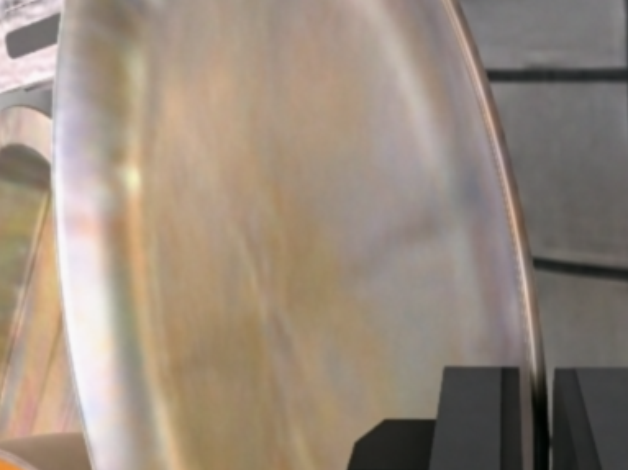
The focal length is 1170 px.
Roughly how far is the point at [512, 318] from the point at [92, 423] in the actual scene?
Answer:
Close to 125 mm.
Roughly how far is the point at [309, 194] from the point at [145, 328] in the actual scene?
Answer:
Close to 72 mm.
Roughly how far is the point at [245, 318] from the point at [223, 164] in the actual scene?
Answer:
Close to 23 mm.
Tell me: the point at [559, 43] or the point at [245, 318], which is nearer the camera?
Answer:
The nearer one is the point at [245, 318].
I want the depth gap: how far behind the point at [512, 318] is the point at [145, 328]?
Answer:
It's 104 mm farther away.
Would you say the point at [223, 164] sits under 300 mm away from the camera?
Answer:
Yes.
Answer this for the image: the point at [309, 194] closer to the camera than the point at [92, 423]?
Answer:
Yes.
